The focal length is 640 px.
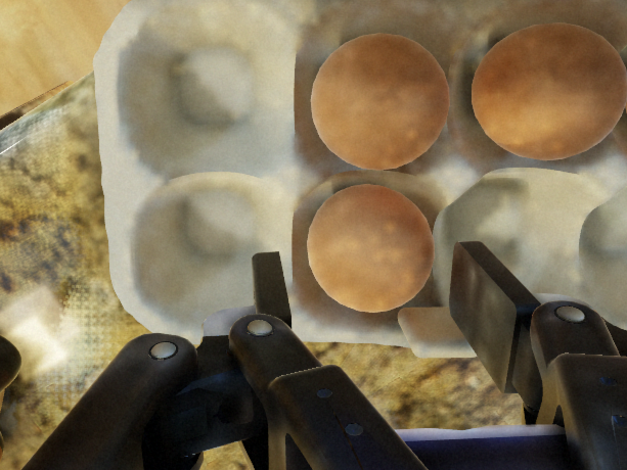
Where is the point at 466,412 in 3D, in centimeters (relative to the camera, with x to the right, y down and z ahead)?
(5.8, 6.8, 25.8)

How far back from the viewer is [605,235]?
0.235 metres

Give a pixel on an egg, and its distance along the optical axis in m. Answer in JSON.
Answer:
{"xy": [383, 246], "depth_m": 0.173}

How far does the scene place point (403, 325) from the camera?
193mm

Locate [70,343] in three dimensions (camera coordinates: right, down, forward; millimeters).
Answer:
(-90, 41, 230)

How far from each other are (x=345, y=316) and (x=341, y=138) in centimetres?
6.5

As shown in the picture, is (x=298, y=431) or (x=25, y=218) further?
(x=25, y=218)

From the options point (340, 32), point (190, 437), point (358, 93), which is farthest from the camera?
point (340, 32)

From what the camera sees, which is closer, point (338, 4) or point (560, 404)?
point (560, 404)

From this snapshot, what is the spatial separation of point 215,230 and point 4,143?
0.077 meters

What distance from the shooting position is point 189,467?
11.8cm

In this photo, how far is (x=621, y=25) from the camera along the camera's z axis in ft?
0.594

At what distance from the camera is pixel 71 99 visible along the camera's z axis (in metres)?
0.200

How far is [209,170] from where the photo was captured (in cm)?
19.0

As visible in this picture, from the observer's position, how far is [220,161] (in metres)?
0.192

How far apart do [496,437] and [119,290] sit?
127mm

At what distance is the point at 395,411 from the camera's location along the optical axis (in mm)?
255

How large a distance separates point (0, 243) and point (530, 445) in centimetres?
18.4
